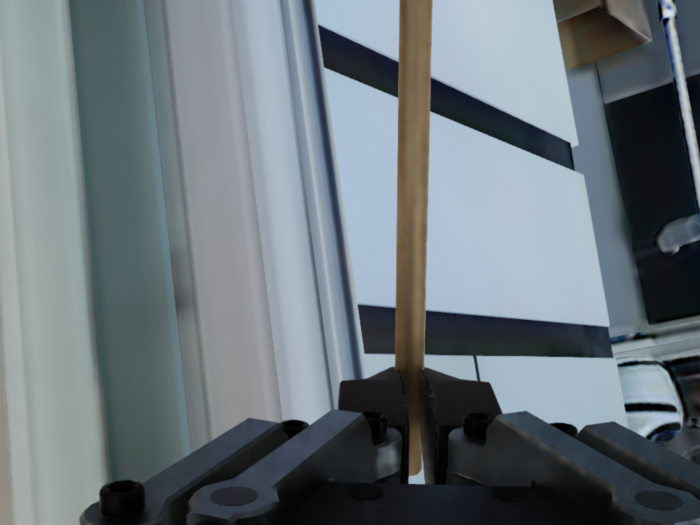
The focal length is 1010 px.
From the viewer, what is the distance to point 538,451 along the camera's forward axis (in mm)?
143

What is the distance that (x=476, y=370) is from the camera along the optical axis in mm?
1150

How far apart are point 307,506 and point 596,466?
3.9 cm

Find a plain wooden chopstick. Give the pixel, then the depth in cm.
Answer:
(411,253), 21.7 cm

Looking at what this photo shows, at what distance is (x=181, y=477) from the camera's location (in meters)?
0.130

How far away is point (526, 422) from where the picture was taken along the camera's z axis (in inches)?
5.93

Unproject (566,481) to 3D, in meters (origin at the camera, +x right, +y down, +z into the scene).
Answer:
(0.029, 0.030, 0.137)

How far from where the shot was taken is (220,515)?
0.388ft

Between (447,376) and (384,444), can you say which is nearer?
(384,444)

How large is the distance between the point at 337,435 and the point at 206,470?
2.2 centimetres

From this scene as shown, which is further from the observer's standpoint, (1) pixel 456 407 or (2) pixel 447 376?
(2) pixel 447 376

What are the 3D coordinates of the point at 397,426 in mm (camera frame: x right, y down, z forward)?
(8, 28, 174)

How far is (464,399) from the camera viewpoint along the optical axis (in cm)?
18.7

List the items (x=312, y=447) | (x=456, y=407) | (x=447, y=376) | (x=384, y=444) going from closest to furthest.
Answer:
(x=312, y=447) → (x=384, y=444) → (x=456, y=407) → (x=447, y=376)

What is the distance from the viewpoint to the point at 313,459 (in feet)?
0.451

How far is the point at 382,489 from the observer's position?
14.2 centimetres

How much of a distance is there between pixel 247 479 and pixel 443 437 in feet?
0.176

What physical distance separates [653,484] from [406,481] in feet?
0.185
